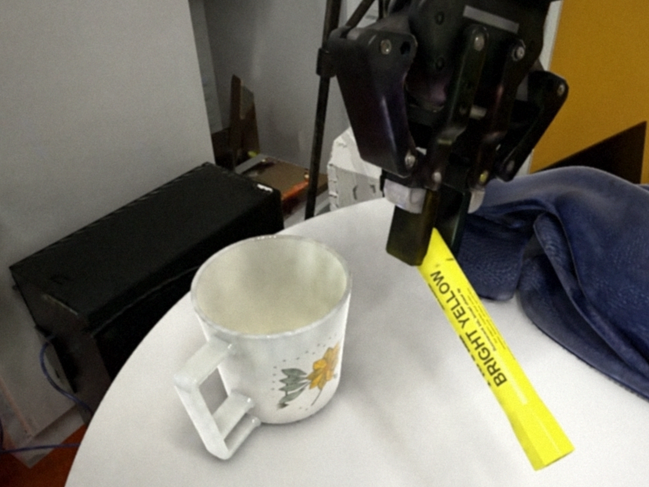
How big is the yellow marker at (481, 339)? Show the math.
True size ≈ 8.0 cm
Edges: (427, 251), (522, 405)
Apparent size = √((522 - 427)² + (405 - 251)²) = 181 px
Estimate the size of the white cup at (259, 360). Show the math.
True size ≈ 13.0 cm
Edges: (244, 439), (284, 235)
Apparent size = √((284 - 244)² + (439 - 235)²) = 208 px
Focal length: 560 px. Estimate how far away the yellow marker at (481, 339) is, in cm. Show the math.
Depth = focal length × true size / apparent size = 560 × 8.0 / 181 = 24.8 cm
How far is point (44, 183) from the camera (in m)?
0.943
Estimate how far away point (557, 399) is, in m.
0.375
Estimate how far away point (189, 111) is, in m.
1.165
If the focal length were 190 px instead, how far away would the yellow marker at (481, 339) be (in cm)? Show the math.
Depth = focal length × true size / apparent size = 190 × 8.0 / 181 = 8.4 cm
